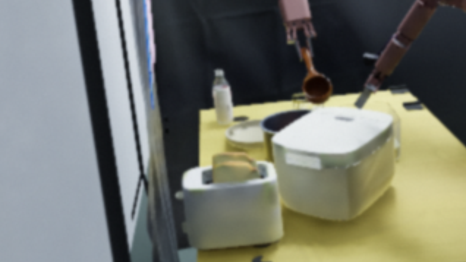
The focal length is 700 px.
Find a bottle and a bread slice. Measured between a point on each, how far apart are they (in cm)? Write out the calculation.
Bottle: at (227, 117), depth ≈ 243.8 cm
Bread slice: at (235, 171), depth ≈ 159.5 cm
Difference across the image ≈ 4.2 cm
Depth difference = 243.8 - 159.5 = 84.3 cm
Total distance = sqrt(difference across the image^2 + depth difference^2) = sqrt(4.2^2 + 84.3^2) = 84.4 cm
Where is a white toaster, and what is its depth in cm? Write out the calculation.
Pixel: (213, 217)
Opposite edges: (184, 211), (279, 201)
Size in pixels = sqrt((279 - 184)^2 + (211 - 201)^2) = 96 px
Real size ≈ 21.8 cm
Depth = focal length * real size / size in pixels = 700 * 21.8 / 96 = 159.0 cm
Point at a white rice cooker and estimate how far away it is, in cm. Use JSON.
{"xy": [323, 154], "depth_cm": 163.4}
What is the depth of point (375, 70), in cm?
167.3
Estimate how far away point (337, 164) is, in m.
1.627
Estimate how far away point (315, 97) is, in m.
2.071
